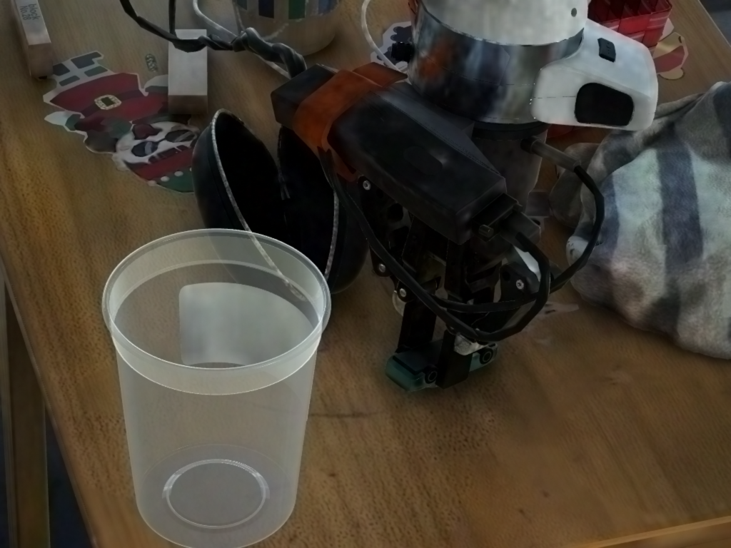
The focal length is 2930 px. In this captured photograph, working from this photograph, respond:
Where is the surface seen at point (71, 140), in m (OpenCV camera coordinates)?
(-0.182, -0.083, 1.819)

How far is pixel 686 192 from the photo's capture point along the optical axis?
1.695 metres

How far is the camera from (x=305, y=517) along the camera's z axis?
5.119ft

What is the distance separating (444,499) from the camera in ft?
5.164

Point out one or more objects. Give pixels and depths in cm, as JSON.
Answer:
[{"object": "wooden block", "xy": [36, 56], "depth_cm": 186.0}, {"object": "clear container", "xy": [223, 416], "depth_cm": 146.7}]

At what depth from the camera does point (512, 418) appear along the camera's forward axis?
1627 millimetres

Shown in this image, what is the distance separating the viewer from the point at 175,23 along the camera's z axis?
1924 mm

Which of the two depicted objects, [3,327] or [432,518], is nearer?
[432,518]

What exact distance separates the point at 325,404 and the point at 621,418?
16.5 cm

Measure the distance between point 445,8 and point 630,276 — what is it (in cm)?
24.6

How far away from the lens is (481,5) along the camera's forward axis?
1.483 meters

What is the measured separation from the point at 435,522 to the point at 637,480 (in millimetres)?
117

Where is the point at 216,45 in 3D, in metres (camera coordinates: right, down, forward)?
(-0.083, -0.127, 1.630)

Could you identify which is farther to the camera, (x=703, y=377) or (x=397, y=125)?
(x=703, y=377)

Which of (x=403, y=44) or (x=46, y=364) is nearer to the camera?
(x=403, y=44)

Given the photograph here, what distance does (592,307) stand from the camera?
1.704 metres

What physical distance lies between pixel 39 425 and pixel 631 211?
1.953ft

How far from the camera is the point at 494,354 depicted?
1.656 metres
